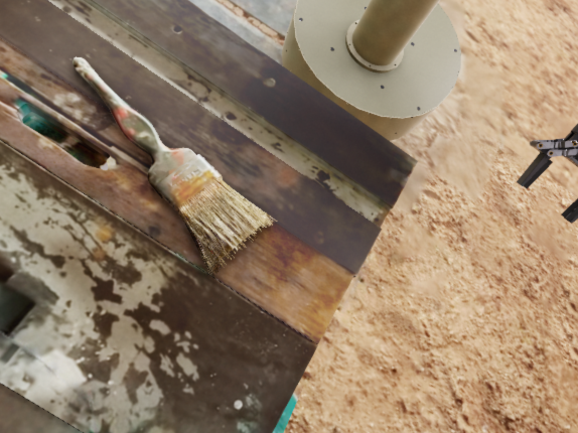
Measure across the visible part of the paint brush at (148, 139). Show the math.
Physical size ≈ 22.6 cm
Edge pixels: (76, 57), (238, 243)
Apparent size = √((238 - 76)² + (243 - 57)²) = 247 px
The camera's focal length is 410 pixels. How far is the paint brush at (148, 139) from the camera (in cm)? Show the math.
Depth = focal length · physical size / apparent size = 410 · 22.6 / 247 = 37.5 cm
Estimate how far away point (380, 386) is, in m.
1.31
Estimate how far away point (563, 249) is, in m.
1.68
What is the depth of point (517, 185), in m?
1.71
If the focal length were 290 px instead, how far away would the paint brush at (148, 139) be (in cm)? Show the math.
Depth = focal length · physical size / apparent size = 290 · 22.6 / 247 = 26.5 cm
